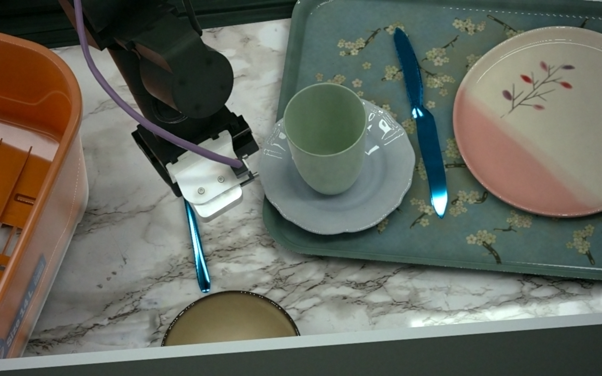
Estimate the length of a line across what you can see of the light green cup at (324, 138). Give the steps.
Actual size ≈ 7.3 cm
Opposite edges: (286, 138), (366, 138)
Size in the image = 366 - 286 = 80 px
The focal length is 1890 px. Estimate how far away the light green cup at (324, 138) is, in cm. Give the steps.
Depth = focal length · actual size / size in the image = 1890 · 7.3 / 80 = 172.5 cm
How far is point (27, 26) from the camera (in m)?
1.945
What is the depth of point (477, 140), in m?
1.836
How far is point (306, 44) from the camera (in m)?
1.908
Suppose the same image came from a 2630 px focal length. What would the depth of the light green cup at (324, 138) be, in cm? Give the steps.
Depth = focal length · actual size / size in the image = 2630 · 7.3 / 80 = 240.0 cm
